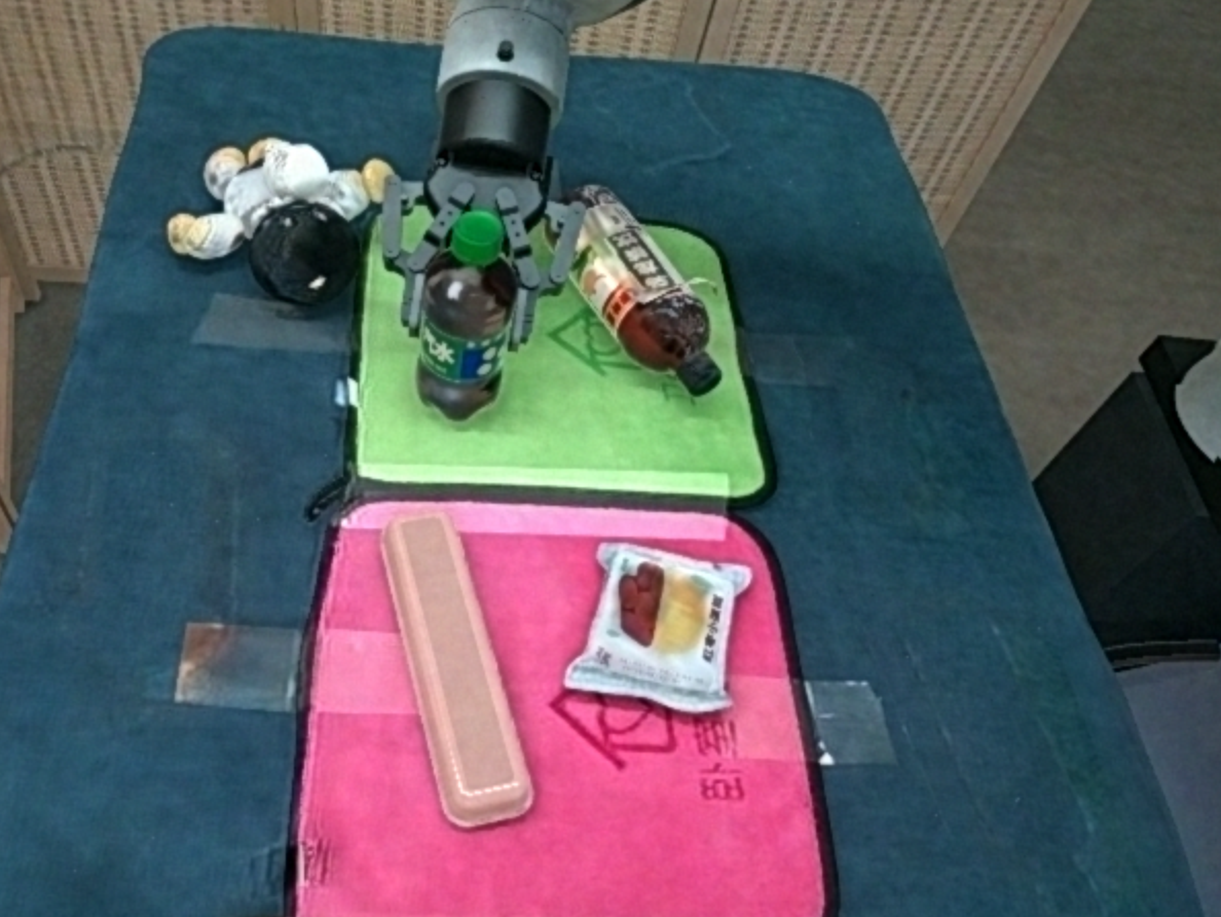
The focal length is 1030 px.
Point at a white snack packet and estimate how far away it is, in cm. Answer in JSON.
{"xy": [650, 626], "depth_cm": 61.5}
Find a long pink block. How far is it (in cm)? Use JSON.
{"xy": [432, 545], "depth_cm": 63.5}
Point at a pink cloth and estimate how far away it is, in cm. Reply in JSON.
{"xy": [623, 778], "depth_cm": 58.6}
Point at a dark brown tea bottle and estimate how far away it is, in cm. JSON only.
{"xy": [621, 249], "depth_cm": 75.6}
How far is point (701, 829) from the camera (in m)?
0.572
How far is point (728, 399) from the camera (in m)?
0.763
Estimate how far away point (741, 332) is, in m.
0.805
